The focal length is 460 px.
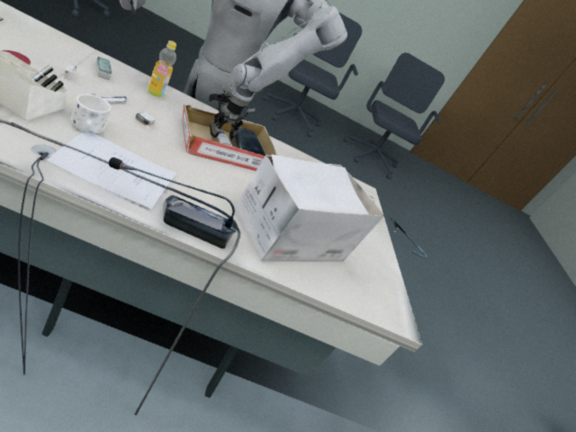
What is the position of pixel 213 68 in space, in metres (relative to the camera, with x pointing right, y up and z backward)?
(-0.303, 0.601, -1.873)

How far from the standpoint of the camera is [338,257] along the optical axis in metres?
1.49

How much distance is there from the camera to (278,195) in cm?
126.3

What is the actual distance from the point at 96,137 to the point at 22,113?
202 mm

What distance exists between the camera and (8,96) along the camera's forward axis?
49.86 inches

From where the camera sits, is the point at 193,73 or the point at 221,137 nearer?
the point at 221,137

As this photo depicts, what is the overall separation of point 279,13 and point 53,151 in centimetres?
95.5

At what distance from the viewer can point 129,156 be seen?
1390 mm

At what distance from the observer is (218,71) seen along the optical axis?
1876mm

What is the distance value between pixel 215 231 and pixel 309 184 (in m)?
0.31

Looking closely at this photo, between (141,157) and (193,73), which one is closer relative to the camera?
(141,157)

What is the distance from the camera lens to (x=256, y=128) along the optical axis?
183.6 cm

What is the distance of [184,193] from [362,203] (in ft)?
1.82

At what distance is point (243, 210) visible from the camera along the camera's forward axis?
140.0 centimetres

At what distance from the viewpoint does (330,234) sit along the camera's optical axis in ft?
4.43

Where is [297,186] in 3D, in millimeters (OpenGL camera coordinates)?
(27, 84, -1311)

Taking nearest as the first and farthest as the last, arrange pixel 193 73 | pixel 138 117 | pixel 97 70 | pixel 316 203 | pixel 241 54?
1. pixel 316 203
2. pixel 138 117
3. pixel 97 70
4. pixel 241 54
5. pixel 193 73

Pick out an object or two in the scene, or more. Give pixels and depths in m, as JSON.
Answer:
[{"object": "white paper sheet", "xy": [144, 187], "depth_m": 1.309}, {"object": "cardboard box", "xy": [320, 239], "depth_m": 1.354}, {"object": "juice bottle", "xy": [166, 59], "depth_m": 1.662}, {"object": "white mug", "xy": [93, 114], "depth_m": 1.341}]
